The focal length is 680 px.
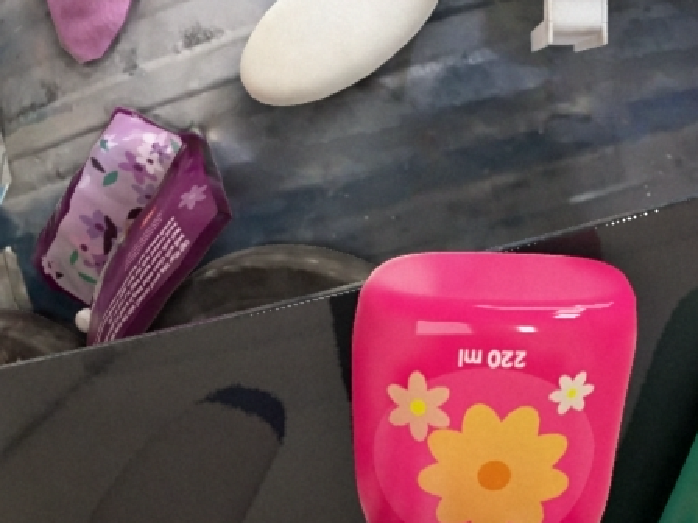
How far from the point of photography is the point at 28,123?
0.501m

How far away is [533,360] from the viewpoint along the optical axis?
129 mm

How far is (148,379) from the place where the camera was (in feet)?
0.673

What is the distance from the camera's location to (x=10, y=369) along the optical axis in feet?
0.712

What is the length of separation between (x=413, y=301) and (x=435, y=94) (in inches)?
12.95

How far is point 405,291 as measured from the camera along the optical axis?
0.140m

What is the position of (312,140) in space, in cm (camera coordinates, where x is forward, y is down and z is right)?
(46.3, -8.3, -2.6)

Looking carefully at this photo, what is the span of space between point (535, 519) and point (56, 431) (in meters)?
0.165

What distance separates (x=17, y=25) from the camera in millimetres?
481

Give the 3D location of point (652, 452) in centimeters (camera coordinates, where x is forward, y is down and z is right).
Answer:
(18.3, 5.9, 8.8)

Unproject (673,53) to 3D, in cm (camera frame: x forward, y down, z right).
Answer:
(40.1, -13.9, 21.6)

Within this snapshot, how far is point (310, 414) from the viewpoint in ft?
0.649

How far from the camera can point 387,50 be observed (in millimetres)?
397

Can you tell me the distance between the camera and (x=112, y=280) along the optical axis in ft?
1.542

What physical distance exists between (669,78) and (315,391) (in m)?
0.347

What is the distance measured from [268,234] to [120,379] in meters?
0.286
